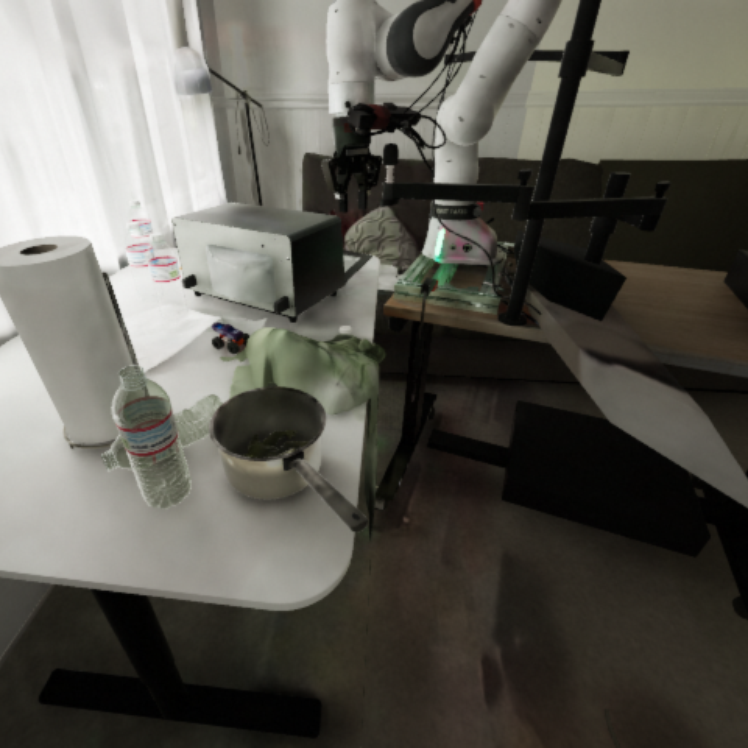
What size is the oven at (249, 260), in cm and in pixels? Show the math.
Actual span ≈ 45.9 cm
Edge pixels: (177, 251), (355, 274)
Span in the image = sqrt((355 - 177)^2 + (274 - 251)^2) = 179 px
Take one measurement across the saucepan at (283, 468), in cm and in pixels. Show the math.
Actual span ≈ 12.1 cm
Edge pixels: (234, 488), (320, 454)
Span in the image = sqrt((320 - 234)^2 + (488 - 454)^2) = 92 px
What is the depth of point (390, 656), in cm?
108.2
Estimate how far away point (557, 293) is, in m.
0.913
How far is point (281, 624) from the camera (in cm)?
115.2
